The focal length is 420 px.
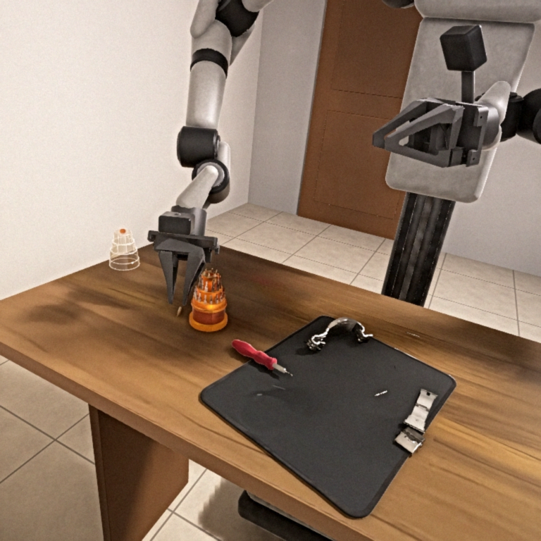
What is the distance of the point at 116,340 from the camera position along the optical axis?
55.3 cm

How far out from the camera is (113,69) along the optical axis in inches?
80.49

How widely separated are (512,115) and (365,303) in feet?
1.138

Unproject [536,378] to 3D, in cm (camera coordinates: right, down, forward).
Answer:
(36.7, 14.9, 57.4)

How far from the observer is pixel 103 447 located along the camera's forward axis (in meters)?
0.786

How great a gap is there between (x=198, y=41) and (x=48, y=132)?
4.717 ft

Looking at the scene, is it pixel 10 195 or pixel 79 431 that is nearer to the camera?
pixel 79 431

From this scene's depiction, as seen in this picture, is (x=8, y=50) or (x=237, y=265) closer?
(x=237, y=265)

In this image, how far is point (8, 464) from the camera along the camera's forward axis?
118.3 centimetres

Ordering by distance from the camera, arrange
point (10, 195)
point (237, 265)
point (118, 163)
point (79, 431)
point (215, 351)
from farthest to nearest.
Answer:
point (118, 163) → point (10, 195) → point (79, 431) → point (237, 265) → point (215, 351)

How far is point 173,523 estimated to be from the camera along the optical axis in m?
1.083

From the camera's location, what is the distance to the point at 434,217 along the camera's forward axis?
885 millimetres

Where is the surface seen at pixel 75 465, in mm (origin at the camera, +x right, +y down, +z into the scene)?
(-565, 565, 1201)

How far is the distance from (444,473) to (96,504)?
3.379 ft

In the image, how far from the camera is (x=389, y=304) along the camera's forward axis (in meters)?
0.722

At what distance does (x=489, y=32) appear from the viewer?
24.86 inches

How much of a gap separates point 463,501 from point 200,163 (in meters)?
0.539
